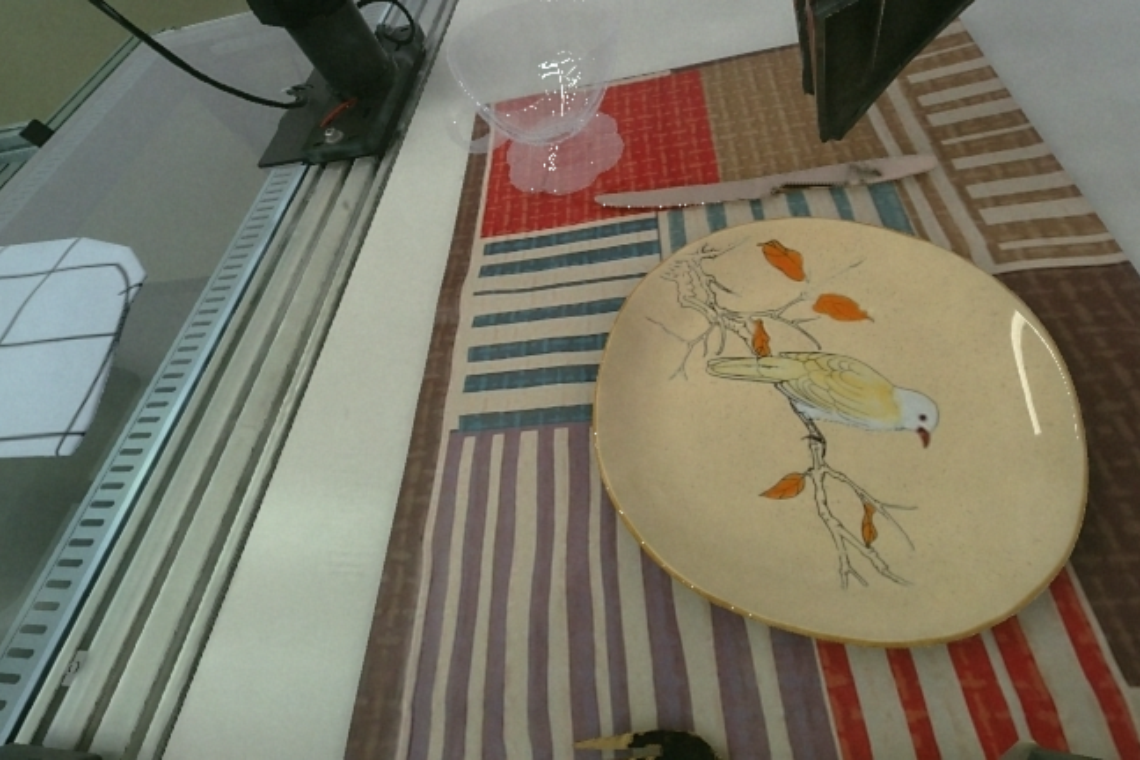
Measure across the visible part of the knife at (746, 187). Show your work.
Real size ≈ 20.4 cm
Edge pixels: (615, 205), (937, 163)
Size in the image = √((937 − 615)² + (205 − 163)²) = 325 px
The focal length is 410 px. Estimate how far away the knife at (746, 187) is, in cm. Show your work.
Distance = focal length × real size ÷ size in the image = 410 × 20.4 ÷ 325 = 25.7 cm
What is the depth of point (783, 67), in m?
0.323
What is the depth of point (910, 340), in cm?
20.1
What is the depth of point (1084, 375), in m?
0.191
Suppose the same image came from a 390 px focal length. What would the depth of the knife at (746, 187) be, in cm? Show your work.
Distance = focal length × real size ÷ size in the image = 390 × 20.4 ÷ 325 = 24.5 cm
